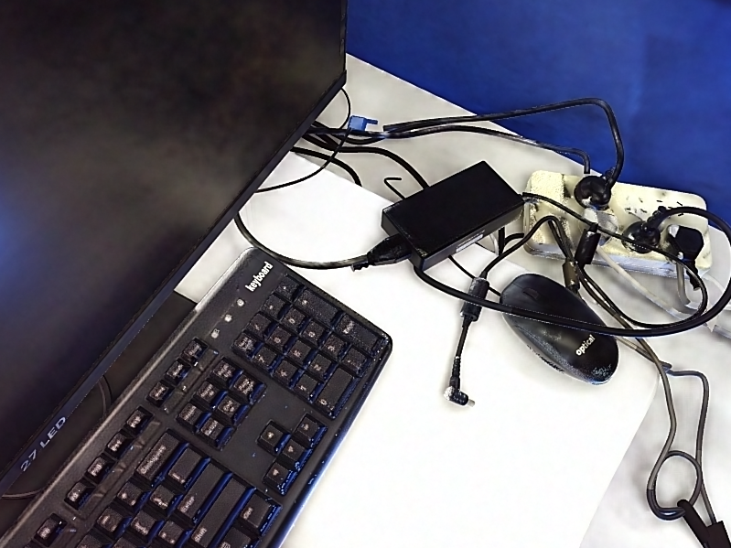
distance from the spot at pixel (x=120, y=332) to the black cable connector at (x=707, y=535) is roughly 483 mm
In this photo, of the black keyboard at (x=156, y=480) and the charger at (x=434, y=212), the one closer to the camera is the black keyboard.
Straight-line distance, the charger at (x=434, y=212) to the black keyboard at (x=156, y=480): 305 mm.
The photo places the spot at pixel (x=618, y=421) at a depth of 480 mm.
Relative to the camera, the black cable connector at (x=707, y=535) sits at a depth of 489 mm.
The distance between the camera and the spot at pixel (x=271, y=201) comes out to 562 mm.
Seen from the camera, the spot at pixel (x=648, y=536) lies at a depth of 497 mm.
